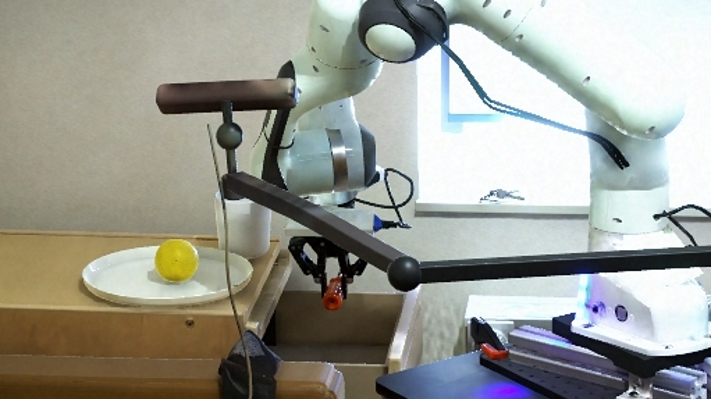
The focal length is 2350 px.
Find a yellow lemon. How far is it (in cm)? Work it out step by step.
Location: (182, 263)
Endpoints: (154, 260), (198, 260)
Apparent size = 198 - 154 = 44 px
Physical size ≈ 6.8 cm
Depth = focal length · physical size / apparent size = 2350 · 6.8 / 44 = 363.2 cm
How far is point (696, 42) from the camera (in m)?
4.218
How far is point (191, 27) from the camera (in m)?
3.884
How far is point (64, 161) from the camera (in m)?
3.978
